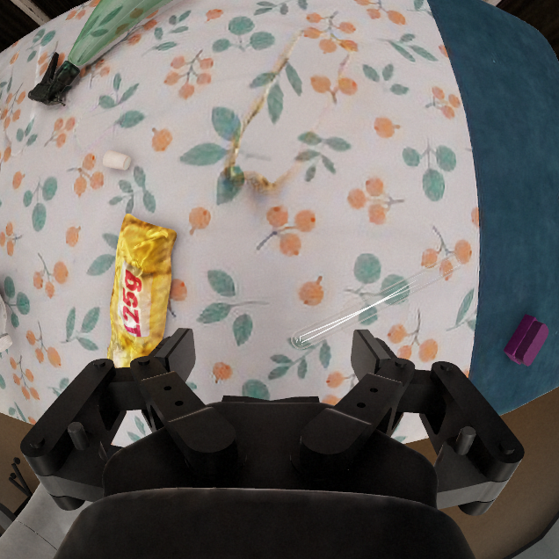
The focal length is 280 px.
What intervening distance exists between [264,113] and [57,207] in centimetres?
27.1

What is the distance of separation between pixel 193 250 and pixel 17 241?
0.28m

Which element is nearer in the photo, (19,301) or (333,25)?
(333,25)

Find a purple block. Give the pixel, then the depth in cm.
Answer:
(518, 352), 27.0 cm

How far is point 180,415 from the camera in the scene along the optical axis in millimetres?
64

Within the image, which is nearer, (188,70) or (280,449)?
(280,449)

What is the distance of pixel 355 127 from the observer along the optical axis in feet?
0.85

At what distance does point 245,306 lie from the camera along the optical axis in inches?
11.13

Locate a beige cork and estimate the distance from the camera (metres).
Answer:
(124,162), 0.246 metres

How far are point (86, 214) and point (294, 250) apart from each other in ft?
0.79

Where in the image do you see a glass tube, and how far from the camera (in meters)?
[308,335], 0.265 meters

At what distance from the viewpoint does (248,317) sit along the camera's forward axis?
11.19 inches

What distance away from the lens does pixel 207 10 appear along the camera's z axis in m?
0.23

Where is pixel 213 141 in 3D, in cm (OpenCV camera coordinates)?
(-6.8, -14.0, 26.1)

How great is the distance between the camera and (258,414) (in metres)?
0.08

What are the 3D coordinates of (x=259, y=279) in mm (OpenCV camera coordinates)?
(-20, 0, 279)

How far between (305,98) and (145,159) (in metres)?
0.18

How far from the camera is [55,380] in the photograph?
29.5 centimetres

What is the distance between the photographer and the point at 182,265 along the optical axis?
27.7 centimetres

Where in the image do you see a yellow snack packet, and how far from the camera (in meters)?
[155, 244], 0.253 meters

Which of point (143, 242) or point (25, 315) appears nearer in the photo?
point (143, 242)
